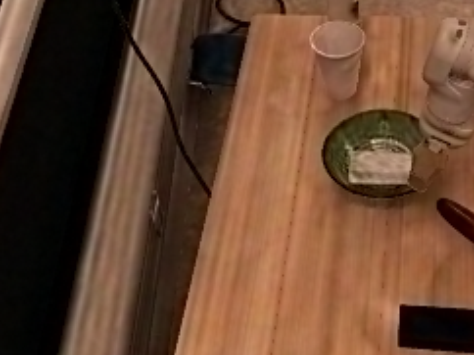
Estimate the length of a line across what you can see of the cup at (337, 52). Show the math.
Physical size ≈ 14.3 cm
Endpoints: (337, 21), (337, 99)
Apparent size = 99 − 21 = 78 px
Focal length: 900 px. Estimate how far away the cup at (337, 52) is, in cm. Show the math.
Distance = focal length × physical size / apparent size = 900 × 14.3 / 78 = 165.0 cm
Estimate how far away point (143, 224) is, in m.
1.54
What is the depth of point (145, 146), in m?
1.66
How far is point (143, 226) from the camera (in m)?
1.54
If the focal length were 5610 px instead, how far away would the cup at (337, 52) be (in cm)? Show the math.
Distance = focal length × physical size / apparent size = 5610 × 14.3 / 78 = 1028.5 cm
